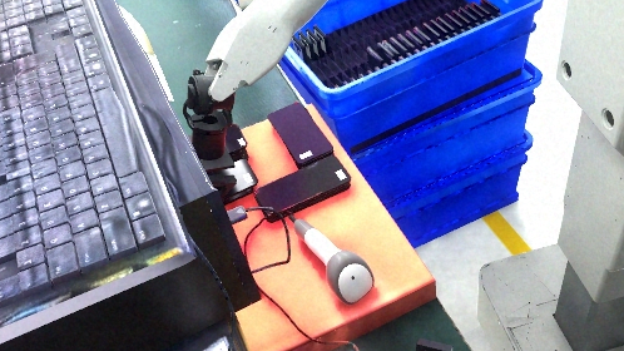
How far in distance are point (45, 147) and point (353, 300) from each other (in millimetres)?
581

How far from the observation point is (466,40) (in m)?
1.52

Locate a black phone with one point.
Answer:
(281,197)

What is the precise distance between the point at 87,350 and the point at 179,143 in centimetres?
19.1

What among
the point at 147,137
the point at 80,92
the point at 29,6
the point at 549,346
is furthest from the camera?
the point at 549,346

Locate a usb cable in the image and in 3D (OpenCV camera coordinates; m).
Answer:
[239, 211], at (-0.073, 0.036, 0.645)

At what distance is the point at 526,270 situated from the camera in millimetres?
1648

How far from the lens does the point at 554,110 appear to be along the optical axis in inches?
93.36

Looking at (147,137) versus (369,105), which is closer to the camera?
(147,137)

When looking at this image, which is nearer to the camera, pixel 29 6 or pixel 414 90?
pixel 29 6

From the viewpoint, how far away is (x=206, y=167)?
1.09 meters

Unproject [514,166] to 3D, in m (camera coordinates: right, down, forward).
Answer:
(0.622, -0.029, 1.962)

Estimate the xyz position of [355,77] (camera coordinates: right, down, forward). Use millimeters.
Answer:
(114, -258, 1674)

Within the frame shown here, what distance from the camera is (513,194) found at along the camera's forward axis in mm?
2086

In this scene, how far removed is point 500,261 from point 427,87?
499 mm

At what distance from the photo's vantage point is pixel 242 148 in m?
1.23

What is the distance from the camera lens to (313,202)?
1.15 metres

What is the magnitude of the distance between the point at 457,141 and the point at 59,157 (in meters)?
1.41

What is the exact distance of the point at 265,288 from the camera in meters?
1.05
